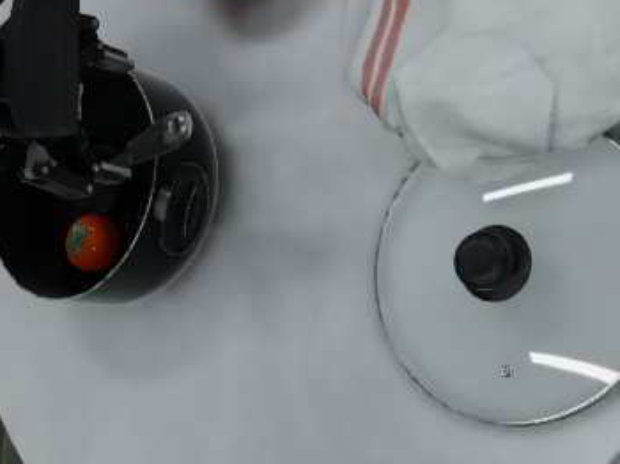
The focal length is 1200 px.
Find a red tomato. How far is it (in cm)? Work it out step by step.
Position in the image: (100, 234)
Edge pixels: (93, 214), (93, 270)
Size in the image = 270 - 214 = 56 px
Physical size: about 5.8 cm
Distance from the camera = focal length * physical size / size in the image = 1200 * 5.8 / 56 = 124.3 cm
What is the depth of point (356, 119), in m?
1.07
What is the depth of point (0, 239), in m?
1.24
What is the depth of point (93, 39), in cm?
97.3
